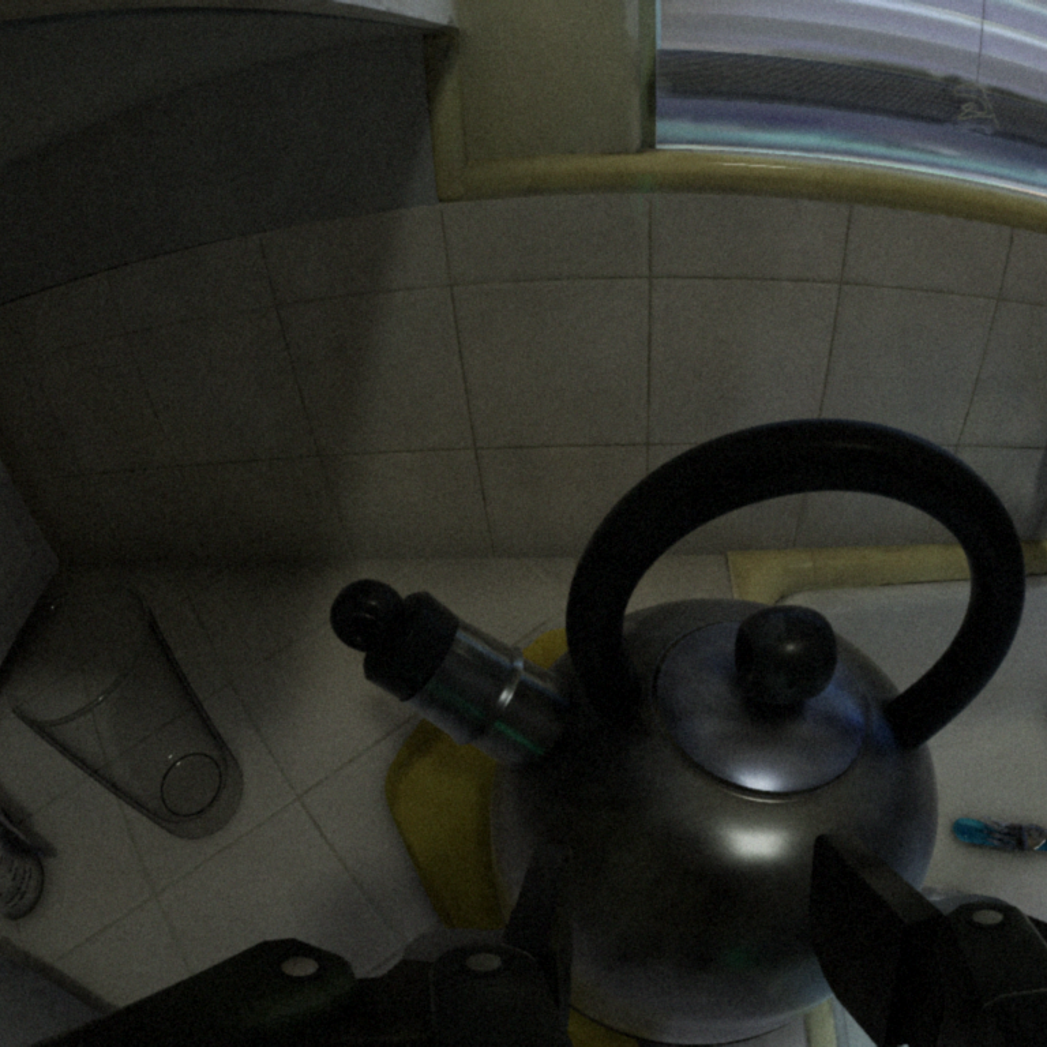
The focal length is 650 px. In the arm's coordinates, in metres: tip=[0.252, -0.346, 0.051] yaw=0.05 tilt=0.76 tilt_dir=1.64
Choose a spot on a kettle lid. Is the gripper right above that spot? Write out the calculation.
Kettle lid: at (762, 719)
Where the gripper would land: (660, 984)
Error right in the picture ≈ 0.032 m
Error up in the picture ≈ 0.073 m
Picture right, in the arm's axes = (cos(yaw), sin(yaw)) = (cos(0.05), sin(0.05)) = (0.999, 0.050)
Picture up, in the arm's axes = (-sin(yaw), cos(yaw)) = (-0.050, 0.999)
Move = error right · picture right + error up · picture up = 0.032 · (0.999, 0.050) + 0.073 · (-0.050, 0.999) = (0.028, 0.075) m
New position = tip + move = (0.252, -0.346) + (0.028, 0.075) = (0.280, -0.271) m
Distance to move = √(0.028² + 0.075²) = 0.080 m
Lined up (within 0.02 m)? 0.080 ≥ 0.02, so no
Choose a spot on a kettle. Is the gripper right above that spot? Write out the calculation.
Kettle: at (708, 862)
Where the gripper would land: (660, 984)
Error right in the picture ≈ 0.013 m
Error up in the picture ≈ 0.030 m
Picture right, in the arm's axes = (cos(yaw), sin(yaw)) = (cos(0.05), sin(0.05)) = (0.999, 0.050)
Picture up, in the arm's axes = (-sin(yaw), cos(yaw)) = (-0.050, 0.999)
Move = error right · picture right + error up · picture up = 0.013 · (0.999, 0.050) + 0.030 · (-0.050, 0.999) = (0.011, 0.031) m
New position = tip + move = (0.252, -0.346) + (0.011, 0.031) = (0.263, -0.315) m
Distance to move = √(0.011² + 0.031²) = 0.033 m
Lined up (within 0.02 m)? 0.033 ≥ 0.02, so no
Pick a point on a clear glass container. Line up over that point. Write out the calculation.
Clear glass container: at (135, 690)
Where the gripper would land: (660, 984)
Error right in the picture ≈ -0.217 m
Error up in the picture ≈ 0.087 m
Picture right, in the arm's axes = (cos(yaw), sin(yaw)) = (cos(0.05), sin(0.05)) = (0.999, 0.050)
Picture up, in the arm's axes = (-sin(yaw), cos(yaw)) = (-0.050, 0.999)
Move = error right · picture right + error up · picture up = -0.217 · (0.999, 0.050) + 0.087 · (-0.050, 0.999) = (-0.221, 0.076) m
New position = tip + move = (0.252, -0.346) + (-0.221, 0.076) = (0.031, -0.270) m
Distance to move = √((-0.221)² + 0.076²) = 0.234 m
Already lined up (within 0.02 m)? 0.234 ≥ 0.02, so no
